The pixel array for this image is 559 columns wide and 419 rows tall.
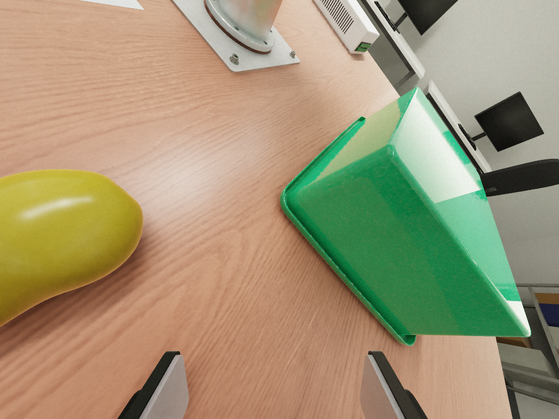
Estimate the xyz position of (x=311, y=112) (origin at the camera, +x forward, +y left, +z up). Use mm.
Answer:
(347, -66, 197)

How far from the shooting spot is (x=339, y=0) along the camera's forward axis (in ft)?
1.866

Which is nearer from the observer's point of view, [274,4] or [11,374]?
[11,374]

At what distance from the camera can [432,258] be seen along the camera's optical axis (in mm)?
168

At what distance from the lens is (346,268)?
0.229 meters

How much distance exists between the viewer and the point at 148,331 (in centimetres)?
12.3

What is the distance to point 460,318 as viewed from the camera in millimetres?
189

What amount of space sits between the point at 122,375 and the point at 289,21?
2.271ft

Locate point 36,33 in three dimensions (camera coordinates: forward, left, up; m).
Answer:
(0.149, 0.210, 0.153)

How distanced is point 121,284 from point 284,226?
15.4 centimetres

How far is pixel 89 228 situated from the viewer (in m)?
0.082

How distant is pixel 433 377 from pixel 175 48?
59.9 cm

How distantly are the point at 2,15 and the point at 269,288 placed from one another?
1.074 ft

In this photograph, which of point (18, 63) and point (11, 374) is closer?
point (11, 374)

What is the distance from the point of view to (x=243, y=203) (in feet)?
0.645

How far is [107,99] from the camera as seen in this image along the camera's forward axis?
16.0 centimetres

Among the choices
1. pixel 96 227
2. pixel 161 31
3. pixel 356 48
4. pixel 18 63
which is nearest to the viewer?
pixel 96 227
